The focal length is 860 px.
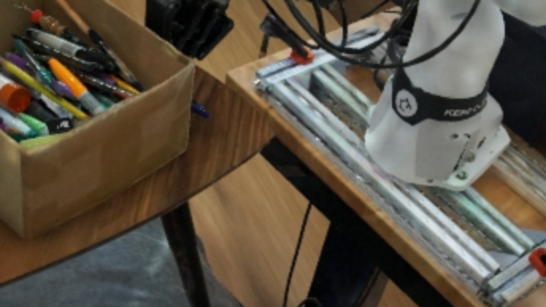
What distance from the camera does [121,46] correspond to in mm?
882

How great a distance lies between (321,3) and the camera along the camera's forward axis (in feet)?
2.942

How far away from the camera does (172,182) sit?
2.790 ft

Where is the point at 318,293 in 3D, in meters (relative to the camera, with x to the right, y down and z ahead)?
(0.074, 0.228, 1.397)

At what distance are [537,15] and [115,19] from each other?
0.441 meters

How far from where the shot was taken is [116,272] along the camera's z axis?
52.20 inches

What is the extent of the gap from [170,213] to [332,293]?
478 mm

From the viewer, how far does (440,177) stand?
1.155m

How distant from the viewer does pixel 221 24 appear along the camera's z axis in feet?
3.059

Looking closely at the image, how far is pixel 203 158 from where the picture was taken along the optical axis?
88.4 cm

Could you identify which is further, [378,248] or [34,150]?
[378,248]

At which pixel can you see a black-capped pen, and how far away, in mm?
(103, 50), 875 mm

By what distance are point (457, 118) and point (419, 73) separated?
79mm

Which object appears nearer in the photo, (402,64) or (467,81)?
(402,64)

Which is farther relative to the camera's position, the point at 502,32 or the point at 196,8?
the point at 502,32

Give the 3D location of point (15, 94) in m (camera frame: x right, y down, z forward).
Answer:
(-0.247, -0.056, 0.832)

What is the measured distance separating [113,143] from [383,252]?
1.822 feet

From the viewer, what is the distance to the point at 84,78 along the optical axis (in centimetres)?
85.4
